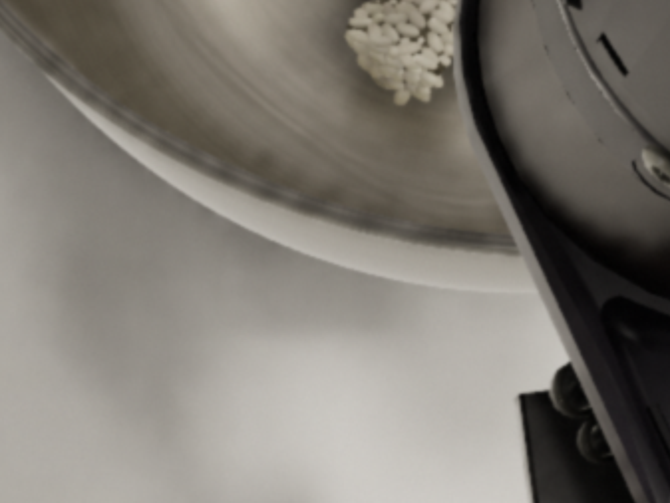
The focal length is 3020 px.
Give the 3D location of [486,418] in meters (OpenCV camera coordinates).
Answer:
(0.026, 0.029, 0.516)

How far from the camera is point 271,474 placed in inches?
20.12

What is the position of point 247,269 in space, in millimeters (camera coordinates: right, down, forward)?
(-15, 3, 525)

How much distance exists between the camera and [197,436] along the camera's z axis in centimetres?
51.3

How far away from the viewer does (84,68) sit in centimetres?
50.8

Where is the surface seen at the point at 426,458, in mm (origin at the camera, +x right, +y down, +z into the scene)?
(16, 35, 513)

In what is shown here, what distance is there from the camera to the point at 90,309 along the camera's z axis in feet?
1.71

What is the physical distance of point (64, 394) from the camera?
51.5 cm

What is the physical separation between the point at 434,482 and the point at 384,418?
1.4 cm

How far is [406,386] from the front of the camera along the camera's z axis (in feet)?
1.70

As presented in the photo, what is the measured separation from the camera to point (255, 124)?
0.53 meters

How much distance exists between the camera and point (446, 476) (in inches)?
20.16

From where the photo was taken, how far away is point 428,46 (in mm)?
518
